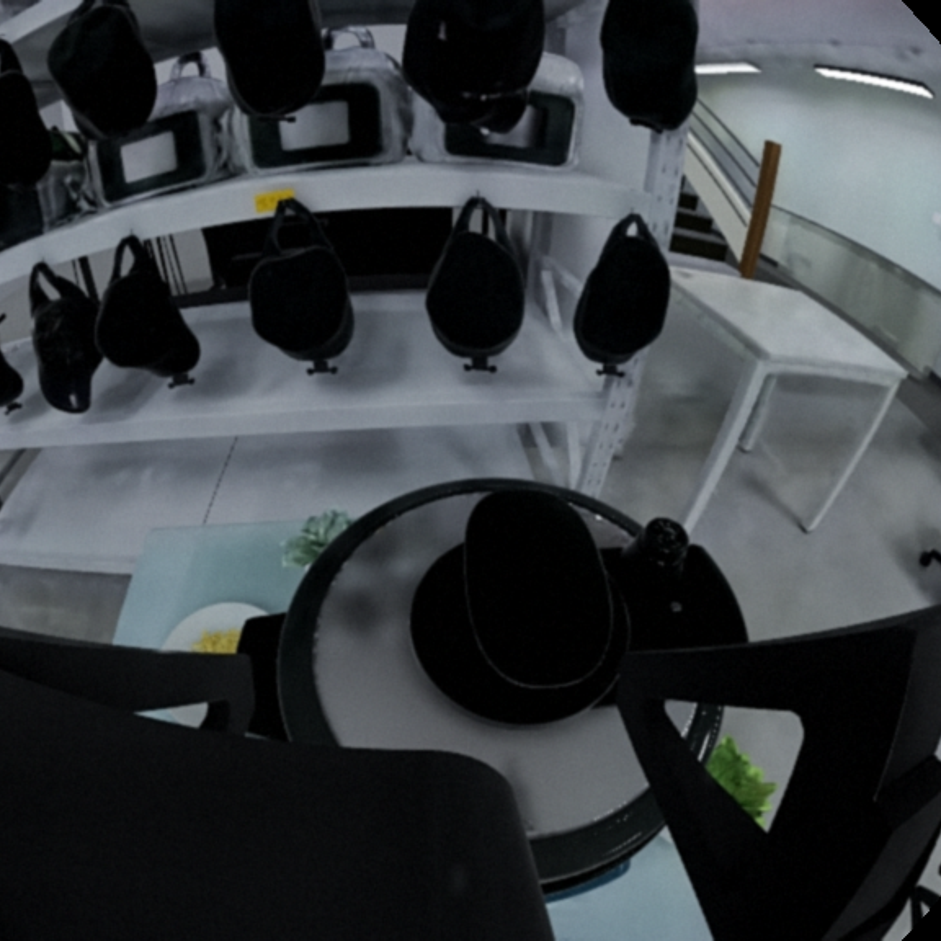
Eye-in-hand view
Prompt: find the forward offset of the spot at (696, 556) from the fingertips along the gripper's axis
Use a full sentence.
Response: The forward offset of the spot at (696, 556) from the gripper's fingertips along the gripper's axis is 12.6 cm.

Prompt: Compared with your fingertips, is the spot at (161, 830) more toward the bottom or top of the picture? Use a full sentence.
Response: The spot at (161, 830) is closer to the bottom edge than the fingertips.

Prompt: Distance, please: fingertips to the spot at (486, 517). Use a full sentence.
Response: The straight-line distance between the gripper tips and the spot at (486, 517) is 10.9 cm.

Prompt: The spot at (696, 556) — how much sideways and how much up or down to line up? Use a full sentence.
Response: Getting the TCP in line with the spot at (696, 556) takes 14.9 cm to the right and 0.3 cm up.

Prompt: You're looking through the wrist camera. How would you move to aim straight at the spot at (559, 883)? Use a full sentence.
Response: To point right at the spot at (559, 883), I need to shift 5.8 cm to the right and 13.7 cm down.

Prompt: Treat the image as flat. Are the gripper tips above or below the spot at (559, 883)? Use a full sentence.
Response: The gripper tips appear above the spot at (559, 883) in the image.

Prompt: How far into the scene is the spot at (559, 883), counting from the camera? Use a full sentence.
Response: The camera is separated from the spot at (559, 883) by 14.4 cm.

